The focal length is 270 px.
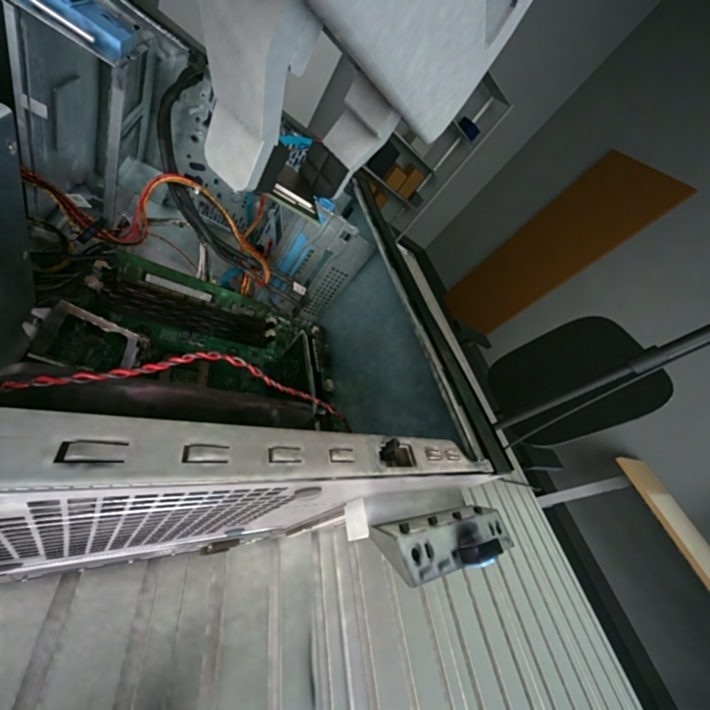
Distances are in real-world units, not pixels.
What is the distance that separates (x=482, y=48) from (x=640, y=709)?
75.2 centimetres

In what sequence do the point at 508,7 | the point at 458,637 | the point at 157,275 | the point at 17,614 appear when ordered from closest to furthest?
the point at 508,7
the point at 17,614
the point at 157,275
the point at 458,637

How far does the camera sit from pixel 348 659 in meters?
0.21

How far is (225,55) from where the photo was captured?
2.57 inches

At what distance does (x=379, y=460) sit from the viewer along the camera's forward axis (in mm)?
107

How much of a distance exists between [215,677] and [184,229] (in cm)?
43.2

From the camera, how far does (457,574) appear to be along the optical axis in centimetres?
31.8

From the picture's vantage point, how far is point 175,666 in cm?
15.9

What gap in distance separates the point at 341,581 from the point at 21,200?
1.087 ft

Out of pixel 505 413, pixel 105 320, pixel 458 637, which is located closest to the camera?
pixel 105 320

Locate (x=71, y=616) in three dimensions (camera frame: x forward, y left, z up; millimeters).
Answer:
(147, 153, -141)

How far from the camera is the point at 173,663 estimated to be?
6.26 inches

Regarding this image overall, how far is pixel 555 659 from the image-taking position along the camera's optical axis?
335 mm

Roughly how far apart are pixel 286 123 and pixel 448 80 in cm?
28.8

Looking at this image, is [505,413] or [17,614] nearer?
[17,614]

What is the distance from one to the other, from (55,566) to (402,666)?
0.910 feet

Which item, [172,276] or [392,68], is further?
[172,276]

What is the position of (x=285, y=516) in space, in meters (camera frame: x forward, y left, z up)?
(0.145, 0.037, -0.085)

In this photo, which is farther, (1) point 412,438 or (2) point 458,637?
(2) point 458,637

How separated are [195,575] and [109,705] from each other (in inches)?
2.24

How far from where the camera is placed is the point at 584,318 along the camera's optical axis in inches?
47.02

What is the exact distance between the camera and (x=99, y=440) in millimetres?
60

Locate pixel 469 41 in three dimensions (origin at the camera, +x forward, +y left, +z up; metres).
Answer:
(0.106, -0.044, 0.121)
